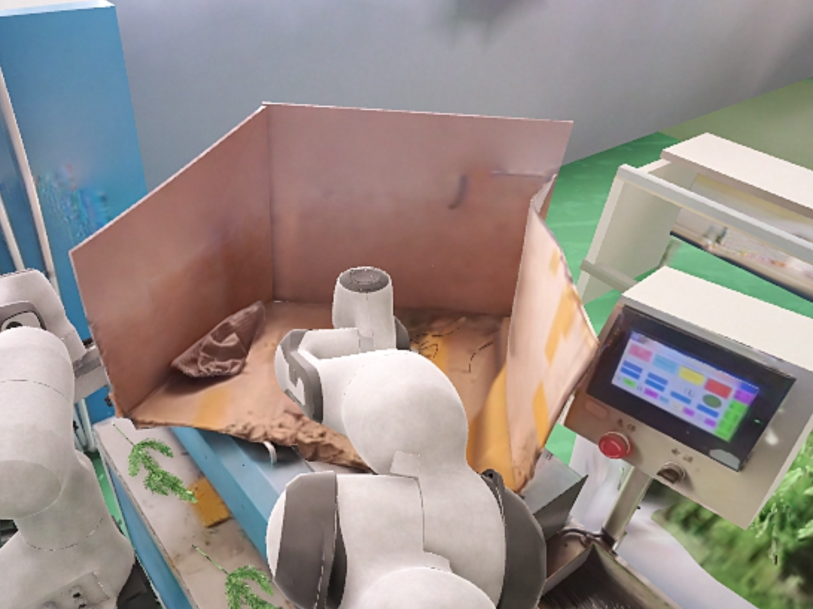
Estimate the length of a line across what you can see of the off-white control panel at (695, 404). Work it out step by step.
Real size ≈ 26.3 cm
Endpoints: (655, 479), (752, 298)
Apparent size = √((752 − 655)² + (479 − 298)²) = 205 px
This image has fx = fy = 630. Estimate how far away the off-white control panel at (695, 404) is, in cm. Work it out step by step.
Distance from the camera = focal length × real size / apparent size = 630 × 26.3 / 205 = 80.8 cm
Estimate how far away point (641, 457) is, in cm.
88.4
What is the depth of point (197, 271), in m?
1.064
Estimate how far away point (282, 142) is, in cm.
110.8
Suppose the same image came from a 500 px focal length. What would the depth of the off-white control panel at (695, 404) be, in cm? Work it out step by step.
Distance from the camera = focal length × real size / apparent size = 500 × 26.3 / 205 = 64.1 cm
